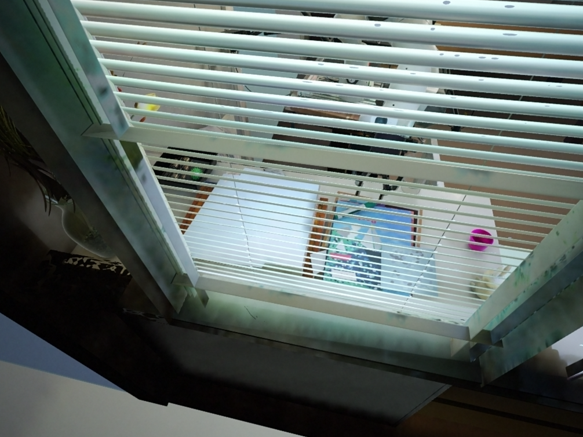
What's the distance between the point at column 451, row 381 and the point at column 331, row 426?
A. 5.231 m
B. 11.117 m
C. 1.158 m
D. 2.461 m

C

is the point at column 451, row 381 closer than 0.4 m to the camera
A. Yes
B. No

B

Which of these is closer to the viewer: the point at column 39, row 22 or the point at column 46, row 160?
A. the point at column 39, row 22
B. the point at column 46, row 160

A

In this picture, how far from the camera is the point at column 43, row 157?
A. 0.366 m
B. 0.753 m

A

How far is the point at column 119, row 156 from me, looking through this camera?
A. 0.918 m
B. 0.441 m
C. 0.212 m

B

